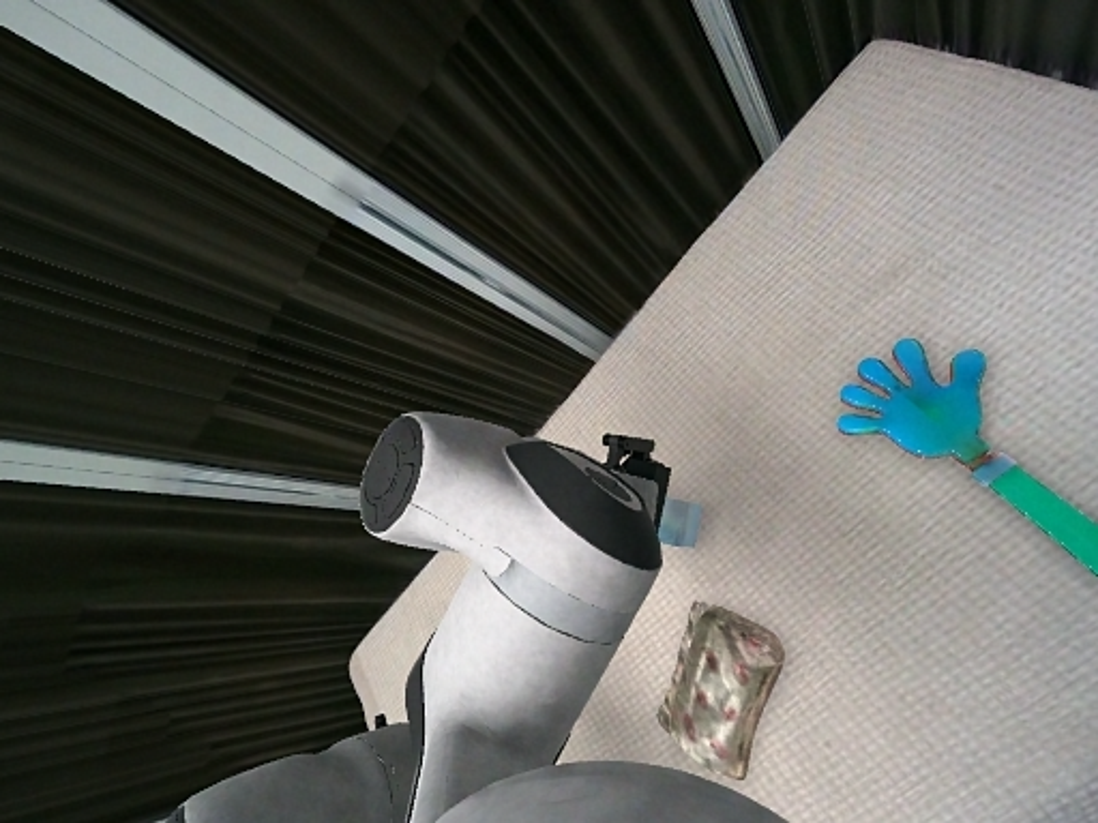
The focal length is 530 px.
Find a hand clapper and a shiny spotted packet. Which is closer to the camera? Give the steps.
Hand clapper: at (940, 429), depth: about 48.7 cm
Shiny spotted packet: at (706, 699), depth: about 53.6 cm
Depths: 48.7 < 53.6
Answer: hand clapper
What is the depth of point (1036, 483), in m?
0.45
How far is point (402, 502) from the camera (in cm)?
28.2
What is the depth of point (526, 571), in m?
0.27
